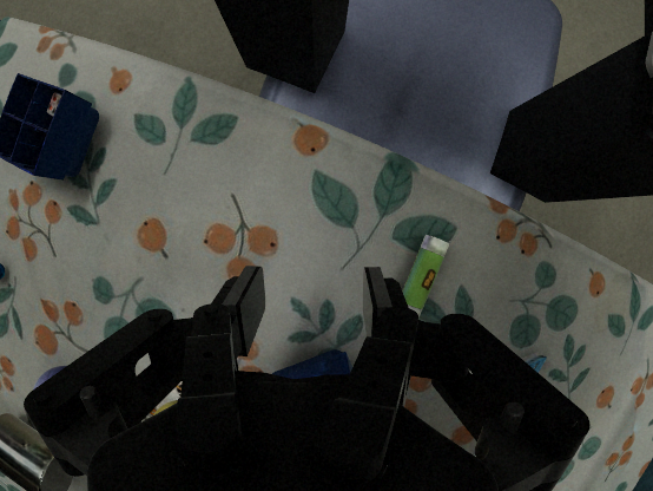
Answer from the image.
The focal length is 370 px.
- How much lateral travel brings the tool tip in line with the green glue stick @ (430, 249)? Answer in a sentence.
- That's 2.8 in to the right.
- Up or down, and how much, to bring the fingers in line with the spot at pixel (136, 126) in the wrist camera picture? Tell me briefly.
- Looks like 2.8 in up.
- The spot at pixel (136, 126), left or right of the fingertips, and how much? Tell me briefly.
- About 5.6 in to the left.
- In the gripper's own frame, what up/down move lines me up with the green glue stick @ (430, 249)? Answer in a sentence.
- It's 0.5 in down in the gripper's frame.
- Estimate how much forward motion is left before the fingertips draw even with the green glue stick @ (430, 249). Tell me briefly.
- 3.3 in ahead.
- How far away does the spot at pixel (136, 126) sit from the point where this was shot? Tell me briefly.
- Somewhere near 9.6 in.
